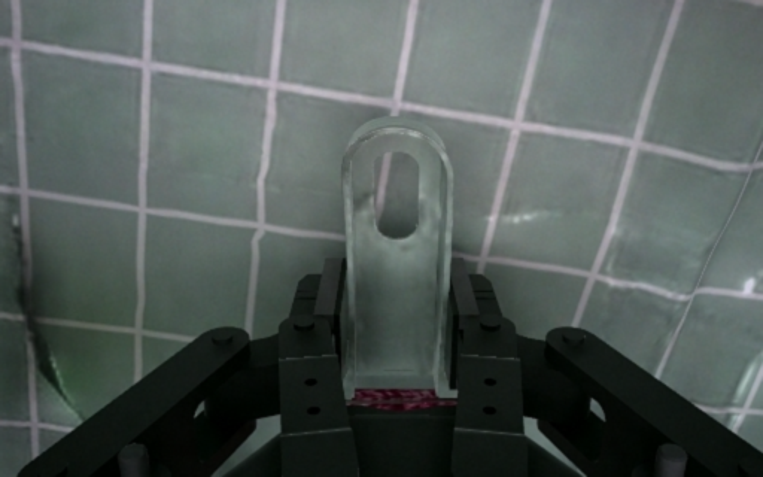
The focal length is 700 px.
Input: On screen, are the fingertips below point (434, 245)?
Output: Yes.
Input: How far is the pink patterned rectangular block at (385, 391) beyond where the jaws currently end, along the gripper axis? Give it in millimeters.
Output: Around 15 mm forward.
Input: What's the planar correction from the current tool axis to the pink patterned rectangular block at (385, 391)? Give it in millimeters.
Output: Go 2 mm left and 43 mm down.
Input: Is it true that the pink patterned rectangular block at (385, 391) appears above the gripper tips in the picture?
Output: No.
